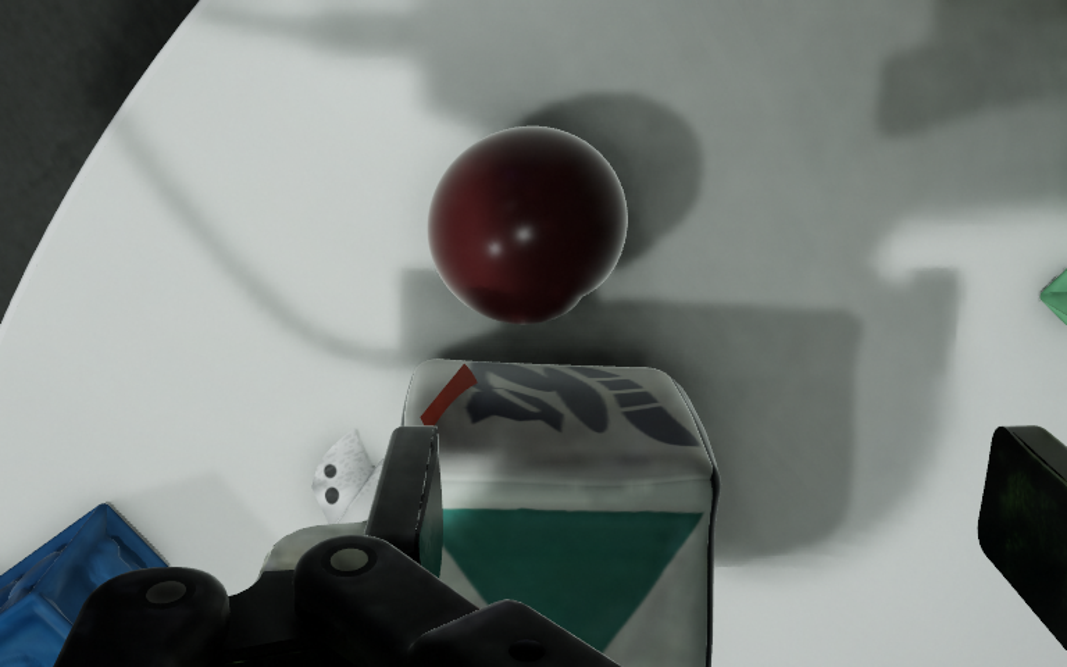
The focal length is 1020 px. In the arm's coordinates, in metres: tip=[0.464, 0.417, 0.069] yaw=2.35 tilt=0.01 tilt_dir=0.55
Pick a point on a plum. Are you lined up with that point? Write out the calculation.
Plum: pixel (560, 211)
Going straight down, the gripper lands at: (615, 238)
Gap right in the picture ≈ -0.019 m
Gap up in the picture ≈ 0.019 m
Picture right, in the arm's axes = (cos(yaw), sin(yaw)) = (cos(2.35), sin(2.35)) = (-0.703, 0.711)
Picture up, in the arm's axes = (-sin(yaw), cos(yaw)) = (-0.711, -0.703)
Move = gap right · picture right + gap up · picture up = -0.019 · (-0.703, 0.711) + 0.019 · (-0.711, -0.703) = (0.000, -0.027) m
Goal = tip + move = (0.464, 0.417) + (0.000, -0.027) = (0.464, 0.390) m
Length of the move = √(0.000² + (-0.027)²) = 0.027 m
Lined up (within 0.02 m)? 0.027 ≥ 0.02, so no
